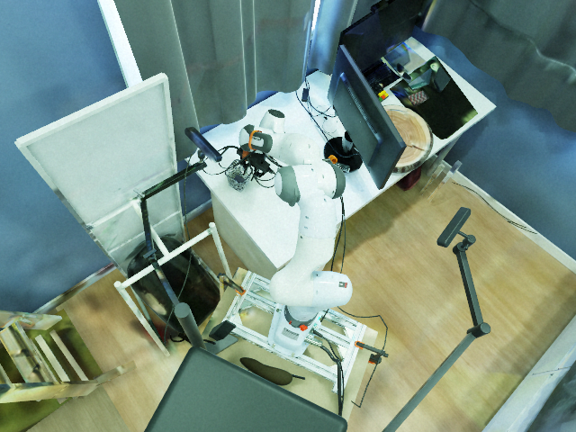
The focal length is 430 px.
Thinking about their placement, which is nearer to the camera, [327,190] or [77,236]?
[327,190]

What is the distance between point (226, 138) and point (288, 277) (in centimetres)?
101.4

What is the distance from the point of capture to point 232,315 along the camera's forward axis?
1613 mm

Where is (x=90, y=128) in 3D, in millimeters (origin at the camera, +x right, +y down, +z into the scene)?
(-501, -222, 1094)

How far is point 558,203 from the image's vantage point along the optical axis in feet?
8.28

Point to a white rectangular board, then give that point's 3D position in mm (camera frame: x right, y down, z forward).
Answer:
(122, 123), at (-446, -249, 1166)

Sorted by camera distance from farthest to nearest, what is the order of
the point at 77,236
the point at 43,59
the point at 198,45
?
the point at 77,236 > the point at 198,45 > the point at 43,59

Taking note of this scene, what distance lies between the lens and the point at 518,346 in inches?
98.47

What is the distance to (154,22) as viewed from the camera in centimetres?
121.4

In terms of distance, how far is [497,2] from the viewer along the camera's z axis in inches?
78.59

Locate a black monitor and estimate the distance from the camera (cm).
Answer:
[368,115], 173.9 cm

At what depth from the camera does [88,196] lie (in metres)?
1.38

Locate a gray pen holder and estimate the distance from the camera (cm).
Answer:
(236, 185), 189.3 cm

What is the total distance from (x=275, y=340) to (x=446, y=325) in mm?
1380

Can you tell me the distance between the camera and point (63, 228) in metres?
1.90

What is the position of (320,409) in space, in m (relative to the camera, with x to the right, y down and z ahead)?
(0.102, 0.603, 1.338)

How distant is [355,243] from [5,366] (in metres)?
2.02

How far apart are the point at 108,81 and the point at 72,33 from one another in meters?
0.23

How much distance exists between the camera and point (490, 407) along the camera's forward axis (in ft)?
7.66

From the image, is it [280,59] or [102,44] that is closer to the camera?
[102,44]
